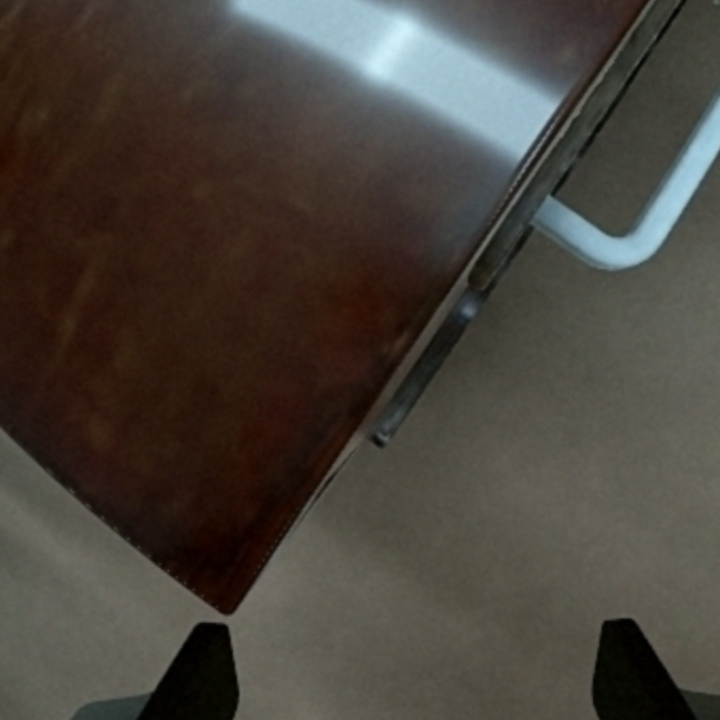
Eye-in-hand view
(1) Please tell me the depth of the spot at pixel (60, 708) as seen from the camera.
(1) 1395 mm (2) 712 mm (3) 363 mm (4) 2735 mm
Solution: 3
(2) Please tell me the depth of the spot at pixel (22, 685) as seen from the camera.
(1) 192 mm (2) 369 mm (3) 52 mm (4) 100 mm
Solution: 2
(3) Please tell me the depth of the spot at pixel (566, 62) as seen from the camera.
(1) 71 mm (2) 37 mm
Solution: 1
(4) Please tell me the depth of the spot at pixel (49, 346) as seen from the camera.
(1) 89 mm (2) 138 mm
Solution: 1
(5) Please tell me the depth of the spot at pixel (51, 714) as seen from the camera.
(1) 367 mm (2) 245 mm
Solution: 1
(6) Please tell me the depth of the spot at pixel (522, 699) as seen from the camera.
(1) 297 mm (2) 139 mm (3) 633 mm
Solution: 1
